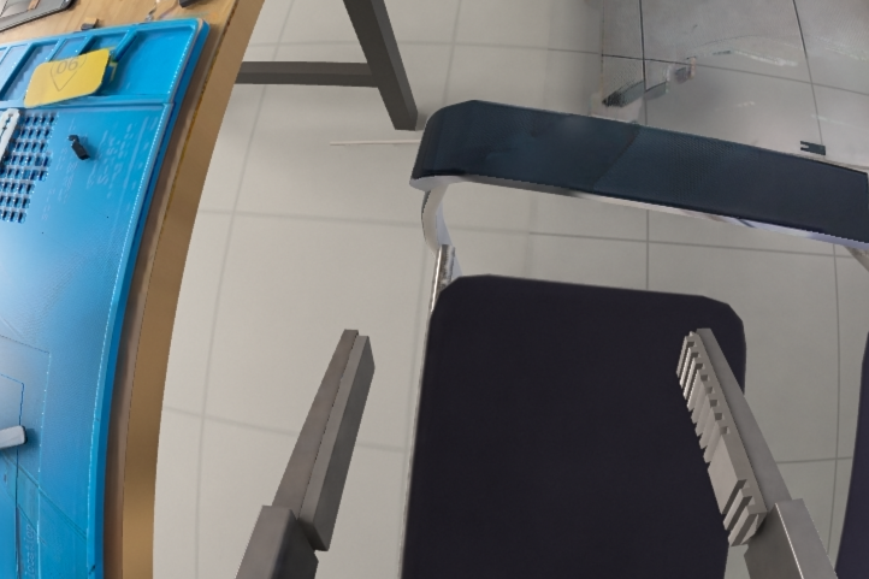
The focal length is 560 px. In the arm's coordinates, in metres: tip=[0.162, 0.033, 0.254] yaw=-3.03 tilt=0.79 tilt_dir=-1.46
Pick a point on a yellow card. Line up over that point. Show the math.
Yellow card: pixel (75, 83)
Spot straight below the gripper: (516, 383)
Error right in the picture ≈ -0.236 m
Error up in the picture ≈ 0.133 m
Picture right, in the arm's axes = (cos(yaw), sin(yaw)) = (cos(-3.03), sin(-3.03)) = (-0.994, -0.111)
Picture up, in the arm's axes = (-sin(yaw), cos(yaw)) = (0.111, -0.994)
Move = error right × picture right + error up × picture up = -0.236 × (-0.994, -0.111) + 0.133 × (0.111, -0.994) = (0.249, -0.106) m
New position = tip + move = (0.162, 0.033) + (0.249, -0.106) = (0.411, -0.073) m
Distance to move = √(0.249² + (-0.106)²) = 0.271 m
Lined up before the move (within 0.02 m)? 0.271 ≥ 0.02, so no
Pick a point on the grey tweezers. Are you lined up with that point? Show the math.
Grey tweezers: pixel (16, 432)
Spot straight below the gripper: (516, 383)
Error right in the picture ≈ -0.239 m
Error up in the picture ≈ -0.047 m
Picture right, in the arm's axes = (cos(yaw), sin(yaw)) = (cos(-3.03), sin(-3.03)) = (-0.994, -0.111)
Picture up, in the arm's axes = (-sin(yaw), cos(yaw)) = (0.111, -0.994)
Move = error right × picture right + error up × picture up = -0.239 × (-0.994, -0.111) + (-0.047) × (0.111, -0.994) = (0.232, 0.073) m
New position = tip + move = (0.162, 0.033) + (0.232, 0.073) = (0.394, 0.106) m
Distance to move = √(0.232² + 0.073²) = 0.243 m
Lined up (within 0.02 m)? 0.243 ≥ 0.02, so no
